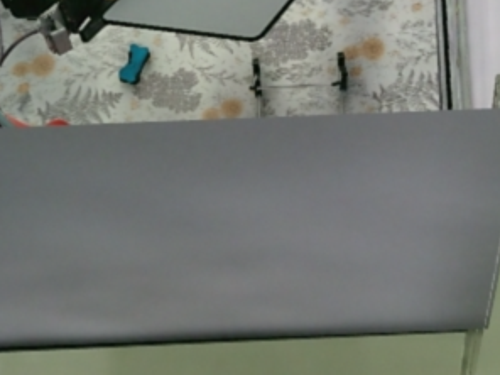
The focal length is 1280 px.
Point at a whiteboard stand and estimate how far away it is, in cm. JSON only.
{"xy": [340, 83], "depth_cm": 231.4}
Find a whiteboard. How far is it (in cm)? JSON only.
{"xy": [198, 2], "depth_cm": 197.9}
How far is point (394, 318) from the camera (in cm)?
212.4
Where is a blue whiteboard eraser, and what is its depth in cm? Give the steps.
Position in the image: (132, 66)
Endpoints: (126, 82), (141, 47)
Size in pixels = √((141 - 126)² + (82 - 47)²) = 38 px
Physical size ≈ 7.2 cm
Depth = focal length × physical size / size in pixels = 1280 × 7.2 / 38 = 242.5 cm
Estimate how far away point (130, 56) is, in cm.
235.5
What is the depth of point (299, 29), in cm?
239.1
